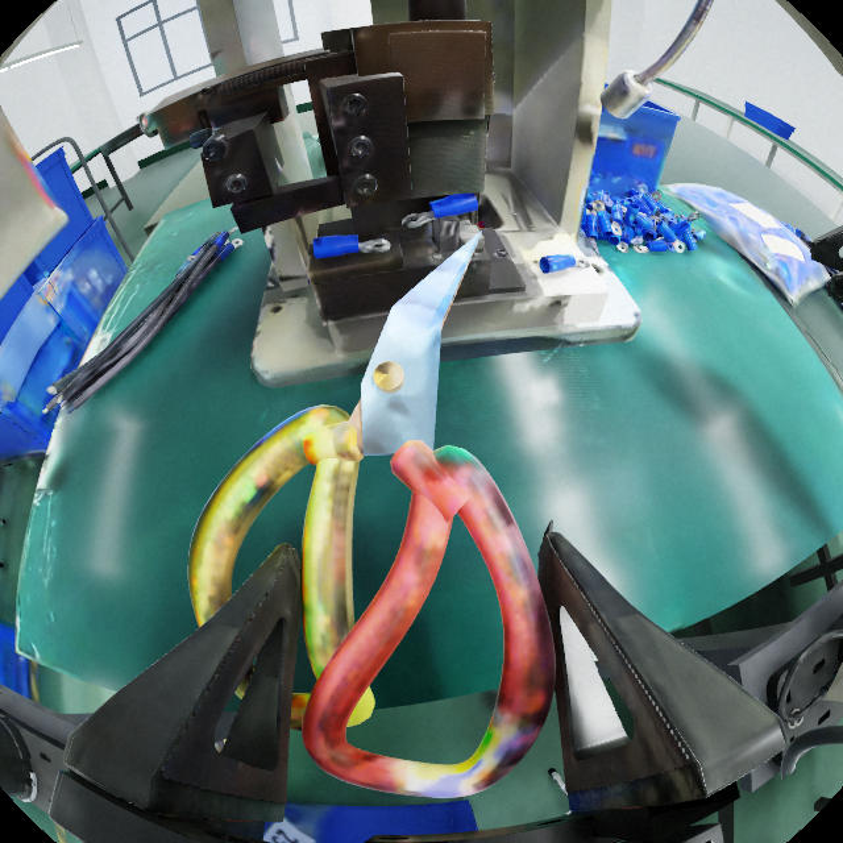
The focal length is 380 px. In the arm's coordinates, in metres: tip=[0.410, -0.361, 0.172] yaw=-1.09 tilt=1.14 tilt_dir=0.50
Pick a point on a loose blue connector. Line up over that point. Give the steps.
Loose blue connector: at (557, 265)
Spot straight below the gripper: (430, 593)
Offset right in the image ≈ 0.090 m
Offset up in the image ≈ 0.184 m
Image right, in the arm's axes = (cos(yaw), sin(yaw)) = (cos(-1.09), sin(-1.09)) = (0.462, -0.887)
Image up, in the arm's axes = (-sin(yaw), cos(yaw)) = (0.887, 0.462)
Move = offset right × image right + offset up × image up = 0.090 × (0.462, -0.887) + 0.184 × (0.887, 0.462) = (0.205, 0.005) m
New position = tip + move = (0.410, -0.361) + (0.205, 0.005) = (0.615, -0.356) m
Distance to move = √(0.205² + 0.005²) = 0.205 m
Lined up to begin with (within 0.02 m)? 0.205 ≥ 0.02, so no
